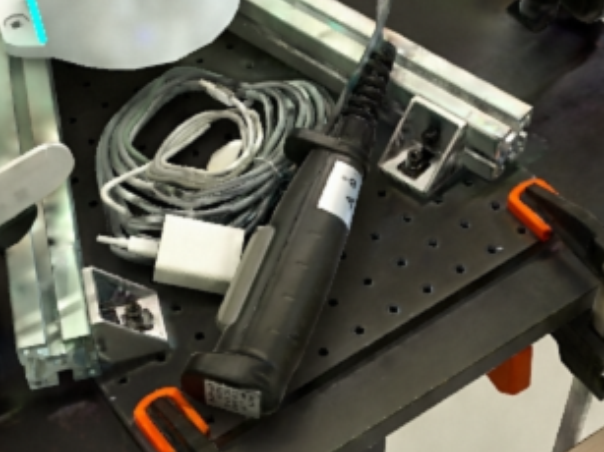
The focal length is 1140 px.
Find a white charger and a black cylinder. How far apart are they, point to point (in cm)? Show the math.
White charger: at (185, 260), depth ~ 65.1 cm
Black cylinder: at (270, 313), depth ~ 60.6 cm
Gap across the image ~ 5.8 cm
Depth gap = 65.1 - 60.6 = 4.5 cm
Distance = sqrt(gap across the image**2 + depth gap**2) = sqrt(5.8**2 + 4.5**2) = 7.3 cm
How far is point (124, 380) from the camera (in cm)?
63.7
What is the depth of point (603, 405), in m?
1.510
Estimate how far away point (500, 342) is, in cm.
66.3
